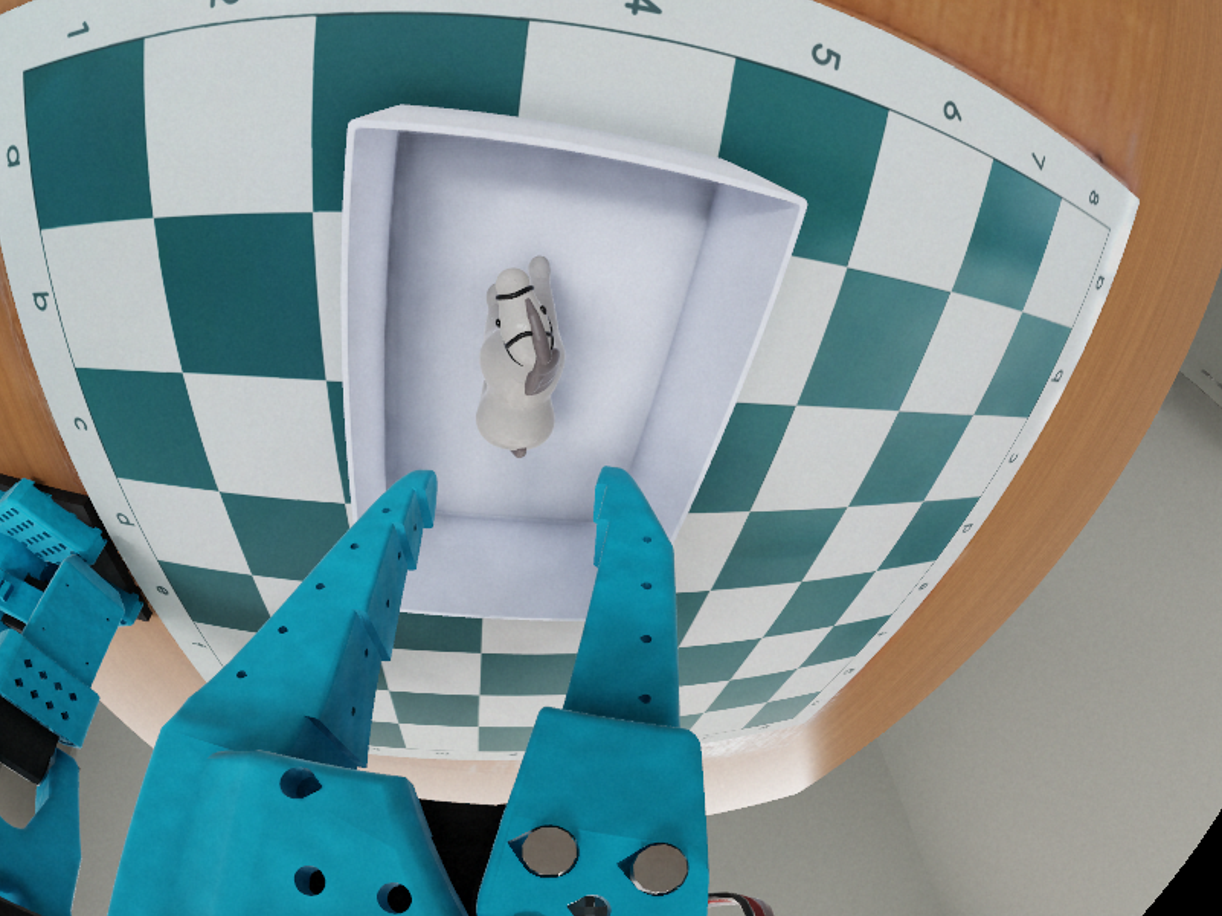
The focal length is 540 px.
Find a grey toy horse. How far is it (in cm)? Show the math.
Location: (522, 420)
Endpoints: (479, 353), (565, 358)
Apparent span = √((565 - 479)² + (358 - 353)²) = 86 px
Physical span ≈ 2.1 cm
Depth = focal length · physical span / apparent span = 540 · 2.1 / 86 = 13.2 cm
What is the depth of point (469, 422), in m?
0.181
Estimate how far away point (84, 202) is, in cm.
12.2
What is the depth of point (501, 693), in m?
0.301
